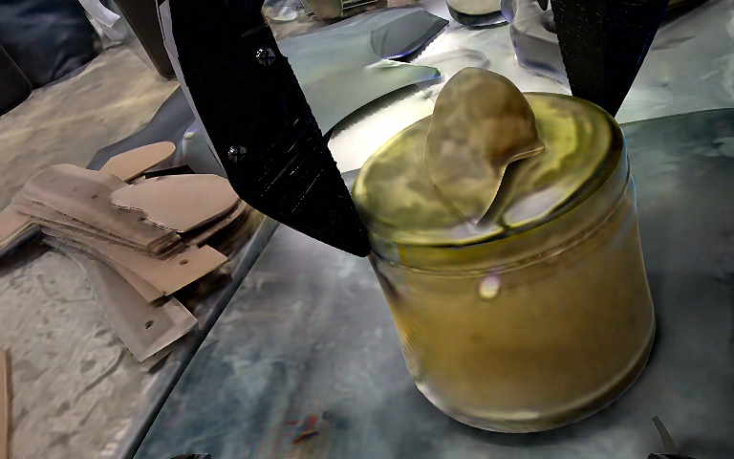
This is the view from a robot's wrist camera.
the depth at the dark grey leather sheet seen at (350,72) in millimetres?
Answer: Roughly 564 mm
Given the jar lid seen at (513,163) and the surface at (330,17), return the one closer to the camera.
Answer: The jar lid seen at (513,163)
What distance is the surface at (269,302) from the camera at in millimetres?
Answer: Roughly 336 mm
